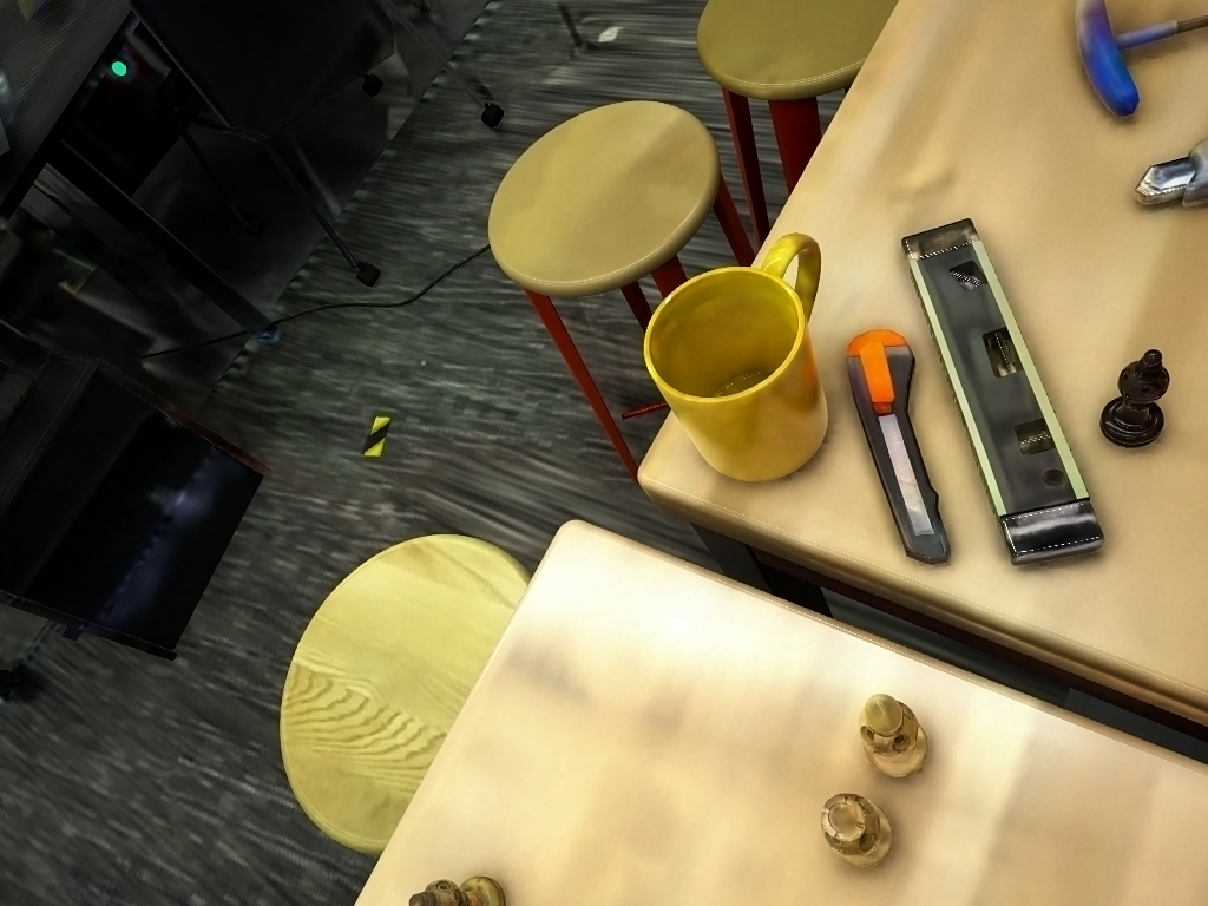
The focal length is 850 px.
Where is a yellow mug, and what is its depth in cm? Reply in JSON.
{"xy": [756, 406], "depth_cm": 42.8}
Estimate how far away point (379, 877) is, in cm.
47.8
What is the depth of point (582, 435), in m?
1.813
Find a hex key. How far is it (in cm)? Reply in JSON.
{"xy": [1097, 53], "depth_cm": 53.7}
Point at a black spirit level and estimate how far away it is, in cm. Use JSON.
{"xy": [975, 306], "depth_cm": 49.4}
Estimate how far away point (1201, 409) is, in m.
0.436
